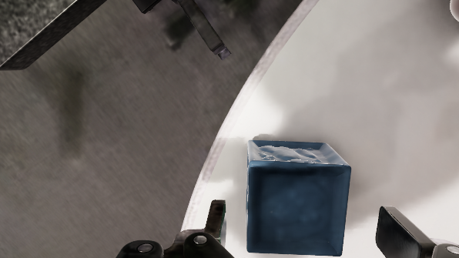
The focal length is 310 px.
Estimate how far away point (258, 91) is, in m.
0.208
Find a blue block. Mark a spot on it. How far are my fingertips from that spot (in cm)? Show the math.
Where the fingertips would meet: at (297, 213), depth ≈ 16.6 cm
Blue block: at (304, 218), depth ≈ 17.4 cm
Ahead = object depth − fingertip depth = 17.4 − 16.6 = 0.8 cm
Right of the fingertips ≈ 0.6 cm
Down from the fingertips ≈ 0.5 cm
Total distance = √(ahead² + right² + down²) = √(0.8² + 0.6² + 0.5²) = 1.1 cm
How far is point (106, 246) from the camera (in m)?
1.461
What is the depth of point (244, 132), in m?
0.215
